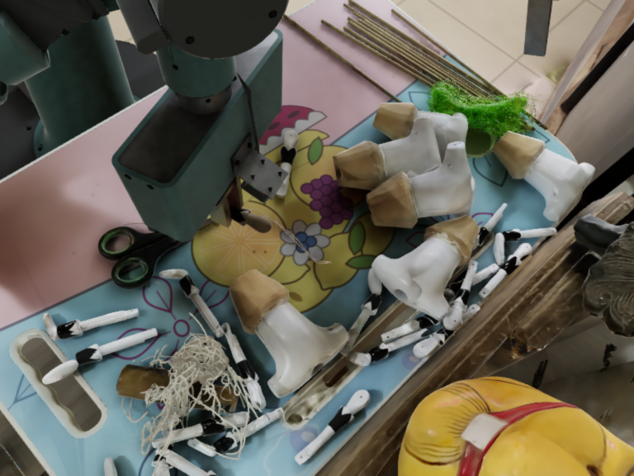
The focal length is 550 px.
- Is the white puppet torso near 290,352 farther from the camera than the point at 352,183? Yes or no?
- No.
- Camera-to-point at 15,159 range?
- 110.0 cm.
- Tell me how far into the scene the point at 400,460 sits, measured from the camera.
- 39.9 cm.
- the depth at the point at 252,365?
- 47.9 cm.
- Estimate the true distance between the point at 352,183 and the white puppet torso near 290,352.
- 18.7 cm.
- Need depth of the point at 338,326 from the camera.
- 47.5 cm.
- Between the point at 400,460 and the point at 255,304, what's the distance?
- 16.8 cm.
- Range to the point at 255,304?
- 46.7 cm.
